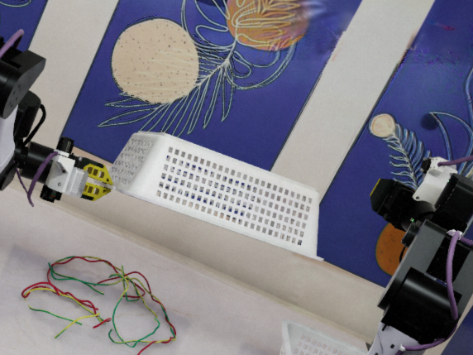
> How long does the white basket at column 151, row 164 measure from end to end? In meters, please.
0.34
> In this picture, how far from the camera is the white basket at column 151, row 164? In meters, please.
1.41
